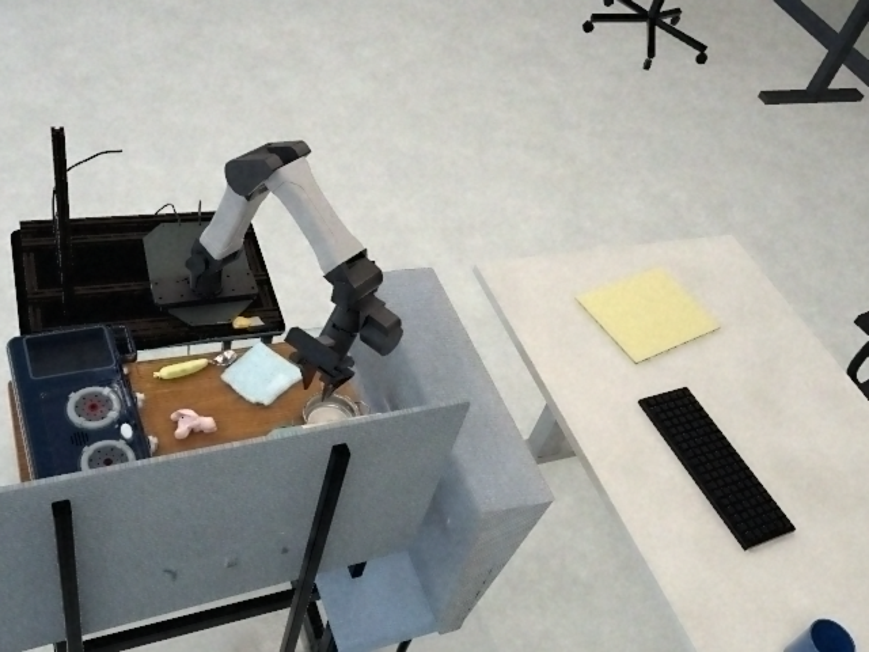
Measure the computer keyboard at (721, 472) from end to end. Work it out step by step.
True span ≈ 35.4 cm
Opposite edges: (663, 392), (770, 540)
Apparent span = √((770 − 663)² + (540 − 392)²) = 183 px
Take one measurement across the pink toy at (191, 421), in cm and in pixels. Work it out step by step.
True span ≈ 5.6 cm
Opposite edges: (178, 425), (211, 417)
Apparent span = √((211 − 178)² + (425 − 417)²) = 34 px
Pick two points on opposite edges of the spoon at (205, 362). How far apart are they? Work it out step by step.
True span ≈ 15.0 cm
Opposite edges: (155, 376), (235, 355)
Apparent span = √((235 − 155)² + (376 − 355)²) = 83 px
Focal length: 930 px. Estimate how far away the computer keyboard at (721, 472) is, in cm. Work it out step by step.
Depth = focal length × true span / apparent span = 930 × 35.4 / 183 = 179.9 cm
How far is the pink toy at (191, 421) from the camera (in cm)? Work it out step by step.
Depth = focal length × true span / apparent span = 930 × 5.6 / 34 = 153.2 cm
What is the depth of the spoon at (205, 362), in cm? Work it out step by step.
Depth = focal length × true span / apparent span = 930 × 15.0 / 83 = 168.1 cm
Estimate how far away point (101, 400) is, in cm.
155.0
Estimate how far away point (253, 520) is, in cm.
138.5
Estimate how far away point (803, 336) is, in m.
2.190
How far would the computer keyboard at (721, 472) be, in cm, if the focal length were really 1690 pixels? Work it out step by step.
Depth = focal length × true span / apparent span = 1690 × 35.4 / 183 = 326.9 cm
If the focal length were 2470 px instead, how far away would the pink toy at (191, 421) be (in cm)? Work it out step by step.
Depth = focal length × true span / apparent span = 2470 × 5.6 / 34 = 406.8 cm
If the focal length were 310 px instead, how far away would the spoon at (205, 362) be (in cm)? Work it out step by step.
Depth = focal length × true span / apparent span = 310 × 15.0 / 83 = 56.0 cm
